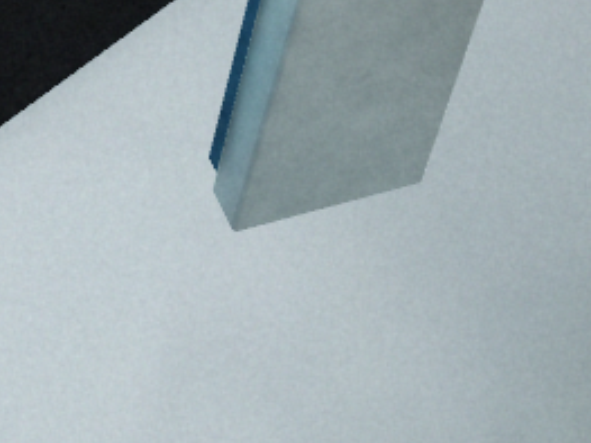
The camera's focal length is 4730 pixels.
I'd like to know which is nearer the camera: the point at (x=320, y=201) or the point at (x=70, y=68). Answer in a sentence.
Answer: In the comparison between the point at (x=320, y=201) and the point at (x=70, y=68), the closer to the camera is the point at (x=320, y=201).
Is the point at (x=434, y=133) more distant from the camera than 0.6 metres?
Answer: No.
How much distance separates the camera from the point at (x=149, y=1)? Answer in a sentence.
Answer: The estimated depth of the point at (x=149, y=1) from the camera is 0.697 metres.
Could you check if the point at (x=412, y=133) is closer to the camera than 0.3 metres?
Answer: No.
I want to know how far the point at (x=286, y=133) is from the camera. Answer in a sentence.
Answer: By my estimate, the point at (x=286, y=133) is 0.487 metres from the camera.
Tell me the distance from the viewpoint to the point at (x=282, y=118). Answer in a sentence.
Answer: Seen from the camera, the point at (x=282, y=118) lies at a depth of 0.484 metres.
